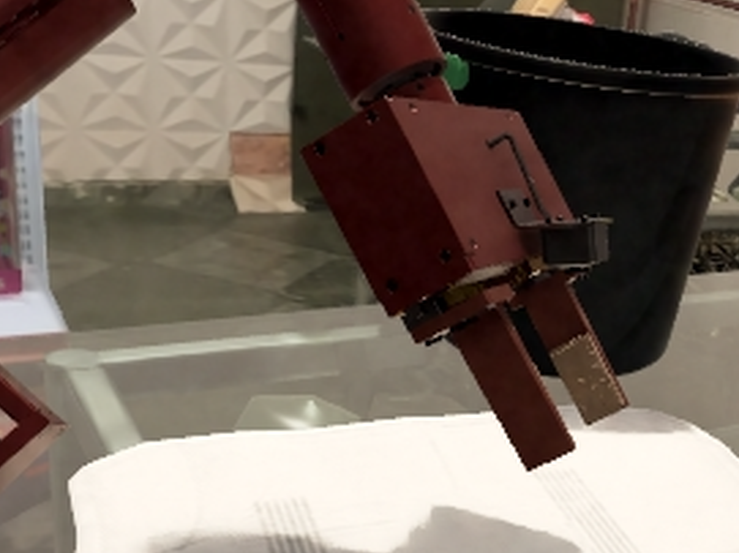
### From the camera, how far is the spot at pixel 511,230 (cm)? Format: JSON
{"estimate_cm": 46.6}

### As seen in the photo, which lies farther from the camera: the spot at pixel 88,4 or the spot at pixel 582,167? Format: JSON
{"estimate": "spot at pixel 582,167"}

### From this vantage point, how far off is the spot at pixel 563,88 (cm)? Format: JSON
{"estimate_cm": 66.0}

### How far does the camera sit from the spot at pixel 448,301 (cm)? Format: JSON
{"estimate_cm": 43.3}

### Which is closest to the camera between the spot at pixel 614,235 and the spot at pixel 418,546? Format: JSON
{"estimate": "spot at pixel 418,546"}

